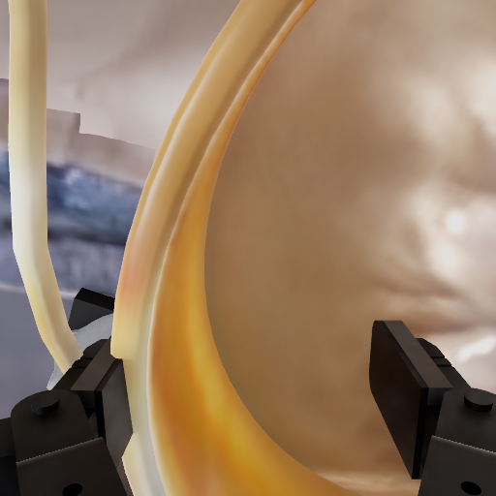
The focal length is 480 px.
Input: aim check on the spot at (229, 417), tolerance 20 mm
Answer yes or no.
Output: no
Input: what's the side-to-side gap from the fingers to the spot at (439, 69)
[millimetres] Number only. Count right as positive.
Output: 55
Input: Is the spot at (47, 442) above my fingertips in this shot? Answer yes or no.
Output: no
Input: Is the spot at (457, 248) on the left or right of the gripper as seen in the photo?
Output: right
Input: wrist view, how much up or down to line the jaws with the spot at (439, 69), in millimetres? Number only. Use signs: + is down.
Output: -78
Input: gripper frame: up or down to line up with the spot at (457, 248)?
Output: up
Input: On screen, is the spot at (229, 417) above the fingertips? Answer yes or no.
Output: no
